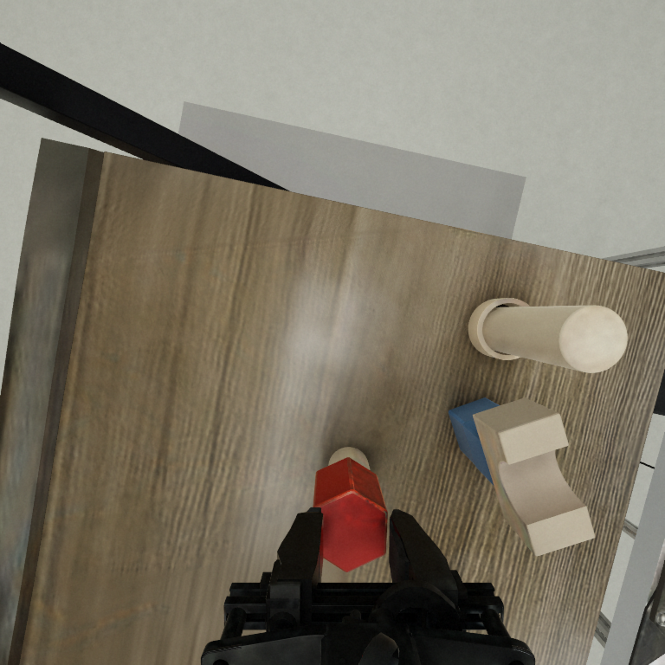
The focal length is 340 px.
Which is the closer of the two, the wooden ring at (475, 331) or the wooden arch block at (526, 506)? the wooden arch block
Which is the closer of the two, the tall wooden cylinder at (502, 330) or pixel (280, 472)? the tall wooden cylinder at (502, 330)
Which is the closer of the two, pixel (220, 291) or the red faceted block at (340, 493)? the red faceted block at (340, 493)
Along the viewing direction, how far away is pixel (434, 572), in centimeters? 12.6 centimeters
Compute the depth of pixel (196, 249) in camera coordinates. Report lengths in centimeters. 23.1 centimeters
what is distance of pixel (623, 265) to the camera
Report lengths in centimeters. 23.5 centimeters
